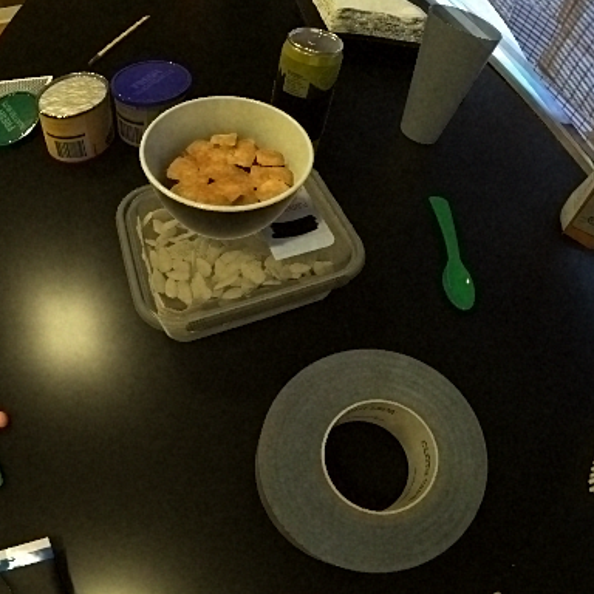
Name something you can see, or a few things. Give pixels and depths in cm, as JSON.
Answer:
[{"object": "tall cup", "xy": [447, 36], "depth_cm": 37.6}, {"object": "grey tape roll", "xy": [296, 472], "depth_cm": 24.7}]

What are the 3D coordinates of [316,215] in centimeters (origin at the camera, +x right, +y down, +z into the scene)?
(1.5, -6.5, 33.8)

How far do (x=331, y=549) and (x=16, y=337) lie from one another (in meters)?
0.283

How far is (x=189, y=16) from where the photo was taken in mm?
628

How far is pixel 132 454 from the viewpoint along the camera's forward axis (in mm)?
282

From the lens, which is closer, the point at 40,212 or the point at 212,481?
the point at 212,481

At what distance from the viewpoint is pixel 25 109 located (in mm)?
418

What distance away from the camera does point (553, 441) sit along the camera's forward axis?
1.065 ft

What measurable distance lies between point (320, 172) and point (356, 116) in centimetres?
13.3

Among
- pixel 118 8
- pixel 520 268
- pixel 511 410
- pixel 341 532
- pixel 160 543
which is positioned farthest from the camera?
pixel 118 8

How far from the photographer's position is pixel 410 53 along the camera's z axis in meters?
0.622

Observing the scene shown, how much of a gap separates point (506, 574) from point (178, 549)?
240 millimetres

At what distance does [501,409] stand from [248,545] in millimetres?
235

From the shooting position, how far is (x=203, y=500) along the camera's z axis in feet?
0.899

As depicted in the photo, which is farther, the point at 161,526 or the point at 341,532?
the point at 161,526

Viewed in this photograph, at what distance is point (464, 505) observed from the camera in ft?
0.804

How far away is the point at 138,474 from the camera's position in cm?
27.5

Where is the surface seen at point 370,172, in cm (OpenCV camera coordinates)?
(8.4, -14.3, 47.2)
